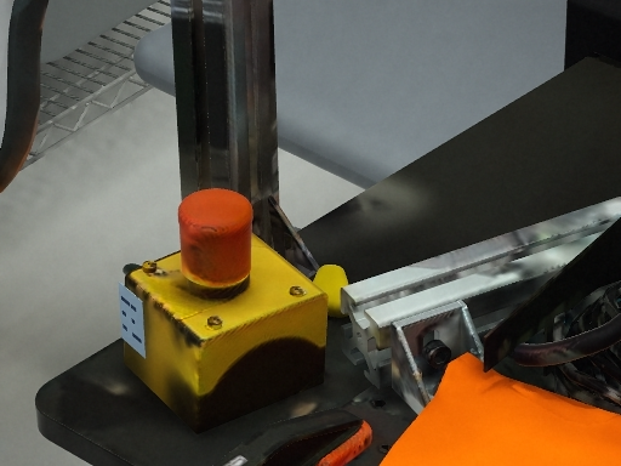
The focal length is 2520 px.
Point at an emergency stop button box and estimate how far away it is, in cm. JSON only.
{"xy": [250, 342], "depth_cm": 122.2}
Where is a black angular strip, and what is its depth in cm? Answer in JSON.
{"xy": [582, 279], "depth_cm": 124.0}
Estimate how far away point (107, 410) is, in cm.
125.1
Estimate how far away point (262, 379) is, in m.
1.238
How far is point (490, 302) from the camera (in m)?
1.246
